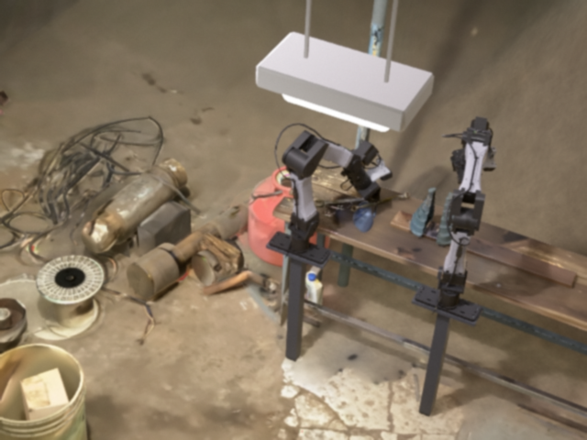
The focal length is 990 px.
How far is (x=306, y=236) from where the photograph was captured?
319.2 cm

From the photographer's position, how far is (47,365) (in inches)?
124.87

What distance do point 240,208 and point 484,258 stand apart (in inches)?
47.13

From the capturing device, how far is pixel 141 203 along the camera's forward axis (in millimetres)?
3906

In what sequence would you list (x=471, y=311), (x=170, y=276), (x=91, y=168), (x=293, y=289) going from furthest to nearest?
(x=91, y=168)
(x=170, y=276)
(x=293, y=289)
(x=471, y=311)

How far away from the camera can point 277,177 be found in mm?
3919

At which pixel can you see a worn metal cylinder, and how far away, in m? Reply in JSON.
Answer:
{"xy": [102, 234], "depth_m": 3.785}

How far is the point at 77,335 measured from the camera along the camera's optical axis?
3.649 metres

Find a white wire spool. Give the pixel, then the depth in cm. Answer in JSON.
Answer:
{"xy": [66, 291], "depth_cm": 355.8}

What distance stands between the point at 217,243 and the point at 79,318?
606 mm

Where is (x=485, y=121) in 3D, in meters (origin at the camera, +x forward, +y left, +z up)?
(2.991, -0.578, 0.297)

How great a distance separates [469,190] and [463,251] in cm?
22.9

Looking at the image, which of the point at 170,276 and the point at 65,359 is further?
the point at 170,276

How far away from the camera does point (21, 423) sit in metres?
2.885

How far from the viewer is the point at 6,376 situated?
3137 millimetres

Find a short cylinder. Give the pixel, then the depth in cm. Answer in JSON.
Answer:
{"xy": [205, 272], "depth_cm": 384.3}

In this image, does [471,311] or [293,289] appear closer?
[471,311]

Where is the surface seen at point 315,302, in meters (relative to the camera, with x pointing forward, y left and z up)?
(3.758, -0.085, -0.310)

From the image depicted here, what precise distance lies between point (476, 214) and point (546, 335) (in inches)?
37.23

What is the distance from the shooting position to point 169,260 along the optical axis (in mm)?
3783
